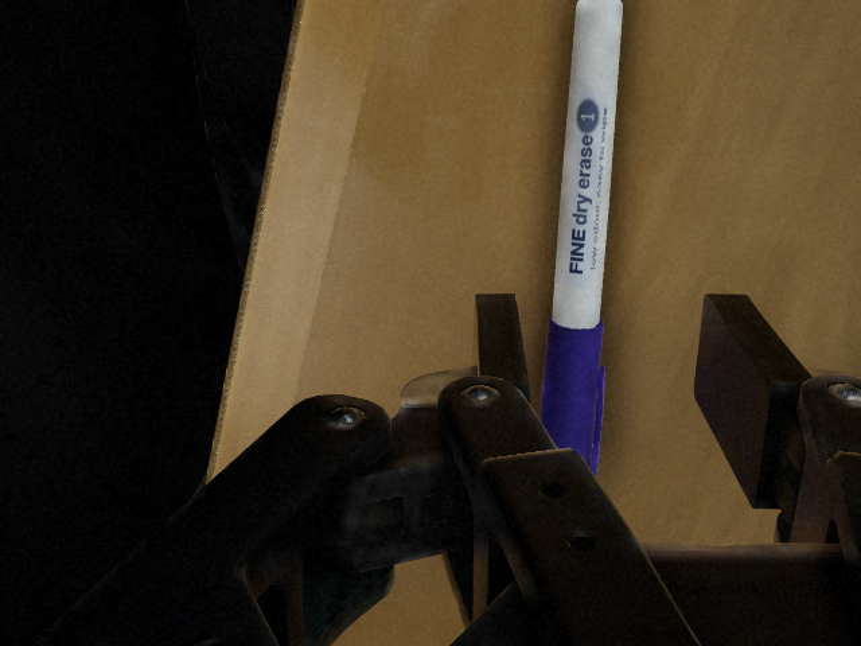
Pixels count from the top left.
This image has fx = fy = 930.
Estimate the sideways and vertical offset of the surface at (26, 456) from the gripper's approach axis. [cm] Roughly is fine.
17cm to the left / 10cm down

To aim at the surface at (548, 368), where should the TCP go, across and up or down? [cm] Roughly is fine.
0cm to the left / 3cm down

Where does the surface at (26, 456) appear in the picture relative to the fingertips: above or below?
below

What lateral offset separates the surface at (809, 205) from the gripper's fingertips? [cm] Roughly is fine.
6cm to the right

